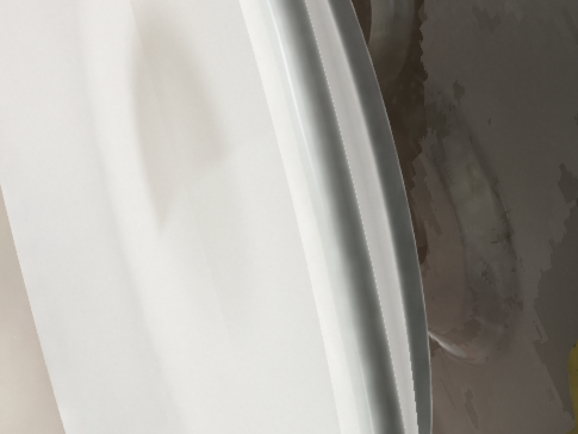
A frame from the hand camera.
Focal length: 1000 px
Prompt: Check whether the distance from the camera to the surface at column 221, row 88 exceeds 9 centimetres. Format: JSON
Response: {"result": true}

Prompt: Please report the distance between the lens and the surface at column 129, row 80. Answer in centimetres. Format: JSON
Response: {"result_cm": 20.9}

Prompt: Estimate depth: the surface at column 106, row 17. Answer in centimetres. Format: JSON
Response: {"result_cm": 21.5}

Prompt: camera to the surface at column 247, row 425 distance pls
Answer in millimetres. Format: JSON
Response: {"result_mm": 189}

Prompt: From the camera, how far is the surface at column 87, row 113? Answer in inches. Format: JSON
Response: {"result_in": 10.1}

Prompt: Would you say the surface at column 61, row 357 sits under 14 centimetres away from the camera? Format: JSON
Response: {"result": false}

